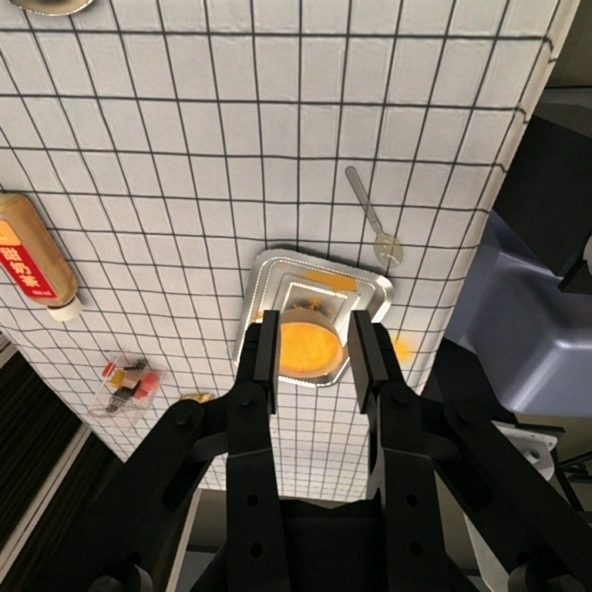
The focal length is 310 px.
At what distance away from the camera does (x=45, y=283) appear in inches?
15.55

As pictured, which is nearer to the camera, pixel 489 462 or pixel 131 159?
pixel 489 462

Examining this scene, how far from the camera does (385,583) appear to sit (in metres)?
0.06

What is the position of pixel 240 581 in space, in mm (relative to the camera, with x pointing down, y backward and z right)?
(56, -61, -11)

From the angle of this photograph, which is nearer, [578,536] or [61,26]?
[578,536]

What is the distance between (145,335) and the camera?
1.683 feet

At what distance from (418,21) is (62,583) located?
1.167 feet

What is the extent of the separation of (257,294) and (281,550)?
0.36 meters

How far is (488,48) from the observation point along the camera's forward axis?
24.7 centimetres

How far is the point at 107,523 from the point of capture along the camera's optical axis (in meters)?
0.07

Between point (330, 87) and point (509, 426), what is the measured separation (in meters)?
0.66

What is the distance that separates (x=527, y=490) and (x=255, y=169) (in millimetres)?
323

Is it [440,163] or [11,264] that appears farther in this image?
[11,264]

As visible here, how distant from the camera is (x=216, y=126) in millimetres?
302

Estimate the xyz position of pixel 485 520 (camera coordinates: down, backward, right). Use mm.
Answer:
(63, -86, 53)

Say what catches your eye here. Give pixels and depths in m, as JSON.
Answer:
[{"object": "spoon", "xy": [392, 251], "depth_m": 0.374}, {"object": "clear plastic box", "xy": [126, 386], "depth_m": 0.503}, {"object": "brown bottle", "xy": [22, 240], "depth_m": 0.359}]

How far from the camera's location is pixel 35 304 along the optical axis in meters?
0.48

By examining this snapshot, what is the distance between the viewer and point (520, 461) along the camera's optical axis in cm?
8.3
